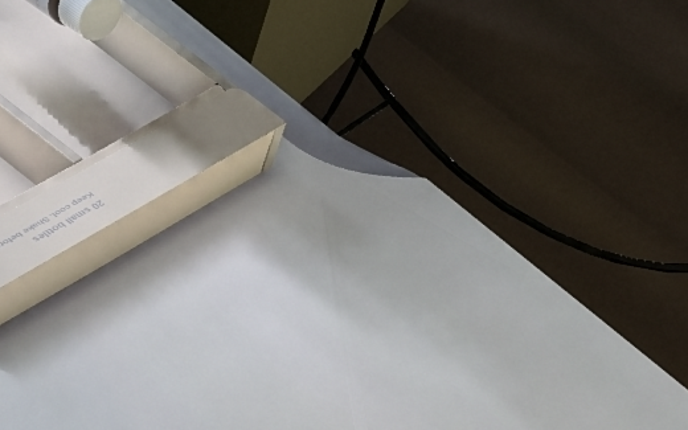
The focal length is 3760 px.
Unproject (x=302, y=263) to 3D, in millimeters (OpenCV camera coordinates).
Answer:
(-17, 20, 1506)

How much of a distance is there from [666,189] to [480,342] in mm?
1289

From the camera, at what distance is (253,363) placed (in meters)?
1.46

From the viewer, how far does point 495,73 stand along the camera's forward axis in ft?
9.27

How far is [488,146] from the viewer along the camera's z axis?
2.76 m

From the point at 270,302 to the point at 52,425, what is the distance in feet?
0.40

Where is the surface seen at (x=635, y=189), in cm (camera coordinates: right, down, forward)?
(21.4, -1.8, 276.4)

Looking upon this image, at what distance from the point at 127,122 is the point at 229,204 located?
0.188 ft

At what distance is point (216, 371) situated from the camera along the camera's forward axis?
56.98 inches

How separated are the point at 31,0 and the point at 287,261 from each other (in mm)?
147

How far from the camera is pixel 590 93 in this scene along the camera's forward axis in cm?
283.6

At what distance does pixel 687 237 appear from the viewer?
2738 mm

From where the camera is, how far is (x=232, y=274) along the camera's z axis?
1491mm

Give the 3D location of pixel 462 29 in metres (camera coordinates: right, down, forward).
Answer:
(0.090, -0.141, 2.854)

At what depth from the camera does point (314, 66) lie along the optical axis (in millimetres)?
2719

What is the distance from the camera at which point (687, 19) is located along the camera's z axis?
2937 millimetres
